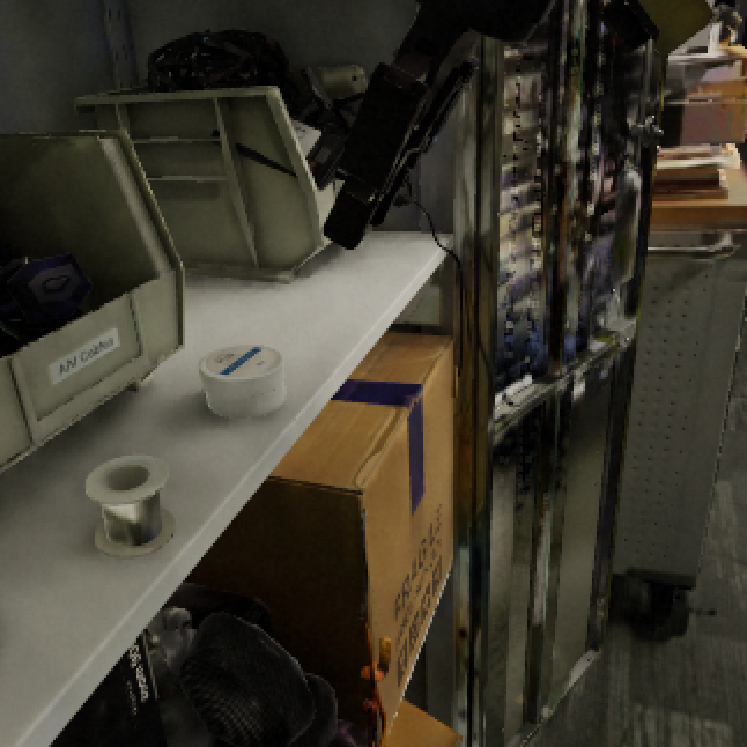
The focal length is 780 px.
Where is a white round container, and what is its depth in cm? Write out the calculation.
Pixel: (250, 389)
Opposite edges: (201, 381), (283, 381)
Size in the image = 283 - 201 = 82 px
Real size ~ 5.3 cm
Depth = focal length * real size / size in the image = 780 * 5.3 / 82 = 50.4 cm
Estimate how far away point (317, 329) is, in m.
0.634
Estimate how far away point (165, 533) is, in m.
0.393
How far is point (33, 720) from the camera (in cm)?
29.5
